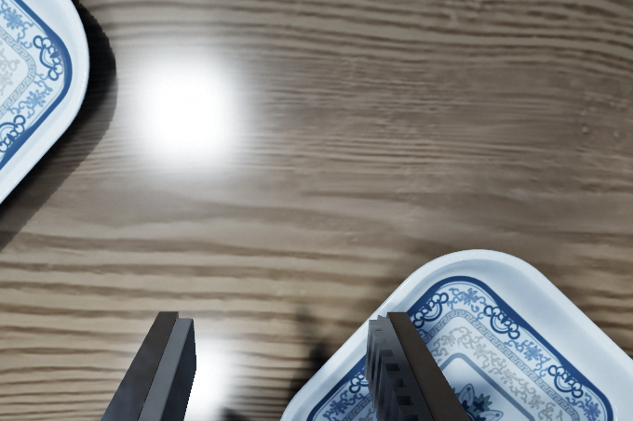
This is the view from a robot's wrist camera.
Say whether pixel (x=109, y=209) is less than 100 mm from the pincer tips.
Answer: No
How far must I translate sideways so my jaws align with pixel (x=575, y=316)? Tell me briefly.
Answer: The left/right gap between the gripper fingers and pixel (x=575, y=316) measures 128 mm to the right.
I want to know the distance between the gripper fingertips and pixel (x=61, y=57). Tell me briefly.
Answer: The straight-line distance between the gripper tips and pixel (x=61, y=57) is 188 mm.
What advance is still needed to bring the fingertips level with pixel (x=575, y=316)? Tell me briefly.
Answer: Along the tool axis, pixel (x=575, y=316) sits beyond the tool tip by 106 mm.
